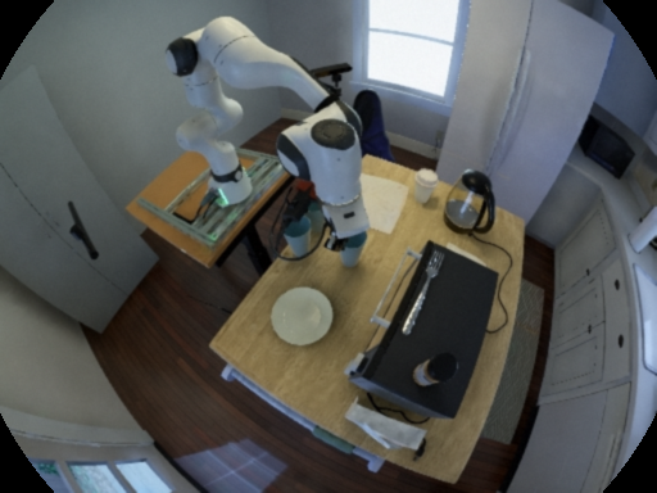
the black toaster oven near 453,316 z distance from camera = 0.47 meters
pixel 187,233 camera range = 0.92 meters
distance camera to pixel 143,421 = 1.14 meters
